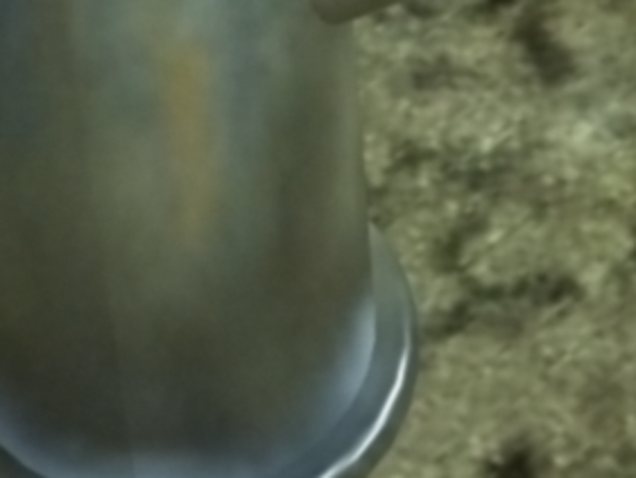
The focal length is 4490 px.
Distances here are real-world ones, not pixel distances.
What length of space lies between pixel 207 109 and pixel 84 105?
10 millimetres

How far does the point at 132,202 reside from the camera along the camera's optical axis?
0.371 meters

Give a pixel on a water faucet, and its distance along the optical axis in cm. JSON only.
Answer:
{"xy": [71, 368], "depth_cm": 39.1}

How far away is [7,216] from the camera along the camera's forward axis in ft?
1.237

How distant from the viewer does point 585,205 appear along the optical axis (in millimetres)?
431

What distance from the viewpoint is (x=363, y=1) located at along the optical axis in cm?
36.9

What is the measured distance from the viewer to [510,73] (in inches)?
17.40

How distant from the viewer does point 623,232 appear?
429 millimetres

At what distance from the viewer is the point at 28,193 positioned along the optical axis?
373 millimetres

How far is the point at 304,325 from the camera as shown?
15.52 inches

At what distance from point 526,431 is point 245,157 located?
56 millimetres

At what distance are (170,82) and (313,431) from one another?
5.7 centimetres

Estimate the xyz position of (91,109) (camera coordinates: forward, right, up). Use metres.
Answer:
(0.362, -0.018, 0.010)

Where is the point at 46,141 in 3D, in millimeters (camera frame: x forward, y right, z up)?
(366, -22, 8)
